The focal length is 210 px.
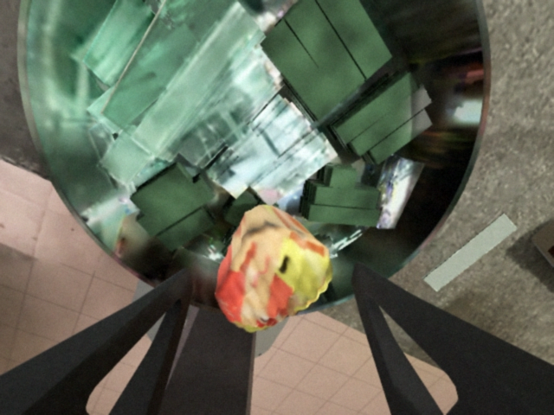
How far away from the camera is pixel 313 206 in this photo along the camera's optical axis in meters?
0.14

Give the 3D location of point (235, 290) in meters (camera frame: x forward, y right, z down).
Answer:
(0.104, -0.021, 0.041)

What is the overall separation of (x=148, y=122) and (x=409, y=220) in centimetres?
17.6

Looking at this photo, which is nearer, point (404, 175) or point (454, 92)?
point (454, 92)

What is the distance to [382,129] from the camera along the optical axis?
12.8 centimetres

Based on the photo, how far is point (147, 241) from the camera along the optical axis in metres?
0.15

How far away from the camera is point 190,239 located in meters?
0.15

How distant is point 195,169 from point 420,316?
0.494ft

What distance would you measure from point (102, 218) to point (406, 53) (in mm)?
221

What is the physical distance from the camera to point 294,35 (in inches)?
4.43

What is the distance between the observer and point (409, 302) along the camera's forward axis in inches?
2.75

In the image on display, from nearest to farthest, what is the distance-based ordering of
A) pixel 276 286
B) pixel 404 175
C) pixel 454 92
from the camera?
pixel 276 286 → pixel 454 92 → pixel 404 175

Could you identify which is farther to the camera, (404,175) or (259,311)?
(404,175)

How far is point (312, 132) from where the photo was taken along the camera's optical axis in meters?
0.13

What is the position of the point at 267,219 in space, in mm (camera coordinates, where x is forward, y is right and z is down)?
(107, -5, 6)

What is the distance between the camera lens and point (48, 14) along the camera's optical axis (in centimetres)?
9.2

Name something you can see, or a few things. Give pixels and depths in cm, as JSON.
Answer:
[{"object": "flat grey strip", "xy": [473, 247], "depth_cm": 20.8}]

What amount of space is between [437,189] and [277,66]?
122mm
